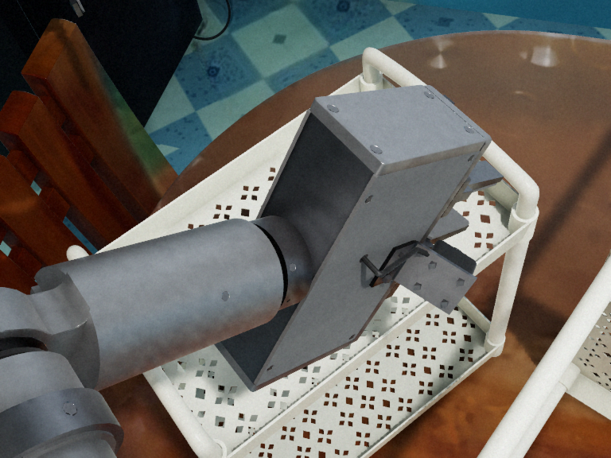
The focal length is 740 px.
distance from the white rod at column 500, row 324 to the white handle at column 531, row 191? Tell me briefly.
Around 22.6 centimetres, point to point.
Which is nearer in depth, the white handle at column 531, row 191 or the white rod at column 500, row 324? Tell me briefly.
The white handle is nearer the lens.
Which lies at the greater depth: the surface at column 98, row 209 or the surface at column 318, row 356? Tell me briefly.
I'd go with the surface at column 98, row 209.
